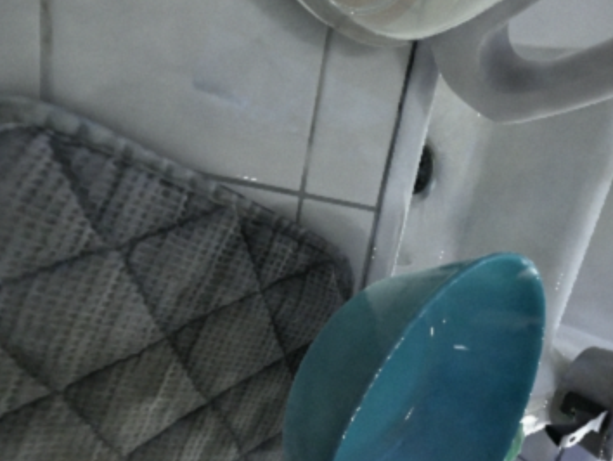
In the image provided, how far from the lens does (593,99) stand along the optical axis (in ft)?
0.44

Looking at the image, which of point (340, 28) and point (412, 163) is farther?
point (412, 163)

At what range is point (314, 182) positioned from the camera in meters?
0.15

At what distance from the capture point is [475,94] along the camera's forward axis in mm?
162

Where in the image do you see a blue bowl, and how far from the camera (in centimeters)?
[406,442], 14.4 centimeters

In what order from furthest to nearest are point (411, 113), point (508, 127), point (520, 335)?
1. point (508, 127)
2. point (411, 113)
3. point (520, 335)

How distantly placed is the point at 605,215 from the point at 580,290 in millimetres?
176

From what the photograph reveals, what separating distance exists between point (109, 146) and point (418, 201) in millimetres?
475

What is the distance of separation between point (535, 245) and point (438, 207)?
0.15m

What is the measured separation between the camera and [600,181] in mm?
412

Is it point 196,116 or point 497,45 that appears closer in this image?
point 196,116

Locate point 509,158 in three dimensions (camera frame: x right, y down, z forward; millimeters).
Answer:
(321, -106, 493)

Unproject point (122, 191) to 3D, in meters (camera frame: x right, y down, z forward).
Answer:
(-0.073, -0.014, 0.098)

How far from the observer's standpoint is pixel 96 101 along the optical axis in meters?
0.10

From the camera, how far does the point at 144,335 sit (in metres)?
0.11

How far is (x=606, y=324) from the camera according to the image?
2.111 ft

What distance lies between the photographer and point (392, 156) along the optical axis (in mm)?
181
